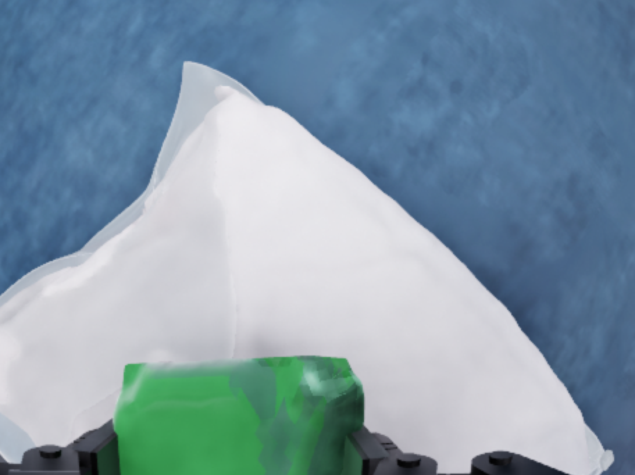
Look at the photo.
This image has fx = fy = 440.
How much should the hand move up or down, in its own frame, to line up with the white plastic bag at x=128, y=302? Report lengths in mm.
up by 45
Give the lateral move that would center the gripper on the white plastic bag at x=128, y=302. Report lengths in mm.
left by 37
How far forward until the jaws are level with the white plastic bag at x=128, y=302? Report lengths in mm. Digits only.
18
